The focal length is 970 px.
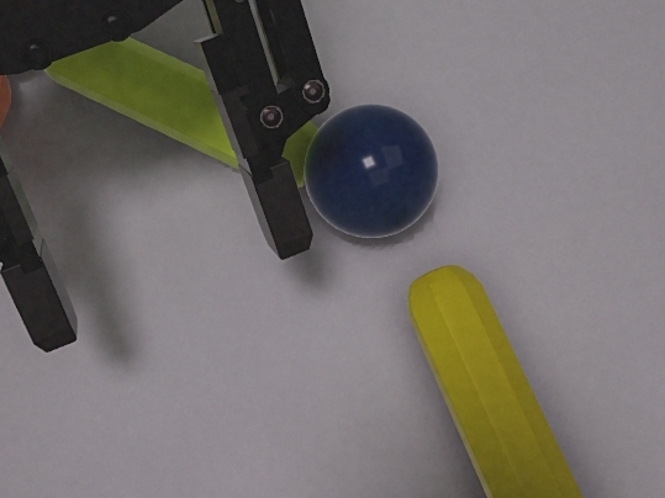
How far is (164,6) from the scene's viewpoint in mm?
181

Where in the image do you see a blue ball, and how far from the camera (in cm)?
(378, 190), 23.0 cm

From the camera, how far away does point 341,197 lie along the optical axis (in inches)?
9.17

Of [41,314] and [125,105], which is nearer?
[41,314]

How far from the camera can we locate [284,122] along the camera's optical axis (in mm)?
193

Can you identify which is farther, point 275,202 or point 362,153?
point 362,153

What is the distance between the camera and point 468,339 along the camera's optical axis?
0.755 ft

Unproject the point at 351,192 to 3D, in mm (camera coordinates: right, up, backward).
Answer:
(4, 13, -231)

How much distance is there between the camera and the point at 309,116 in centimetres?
19.8

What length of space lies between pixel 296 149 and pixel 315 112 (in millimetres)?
53

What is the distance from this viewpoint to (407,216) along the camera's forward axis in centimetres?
23.7

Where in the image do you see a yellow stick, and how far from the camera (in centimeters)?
(502, 409), 22.5 centimeters

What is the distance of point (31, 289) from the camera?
0.191m

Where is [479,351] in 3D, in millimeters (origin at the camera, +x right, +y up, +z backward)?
(34, -24, -229)

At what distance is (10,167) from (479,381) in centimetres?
11.4

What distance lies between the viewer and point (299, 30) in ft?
0.624

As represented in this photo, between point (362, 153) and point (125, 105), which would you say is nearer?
point (362, 153)

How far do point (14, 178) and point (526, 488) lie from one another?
128 millimetres
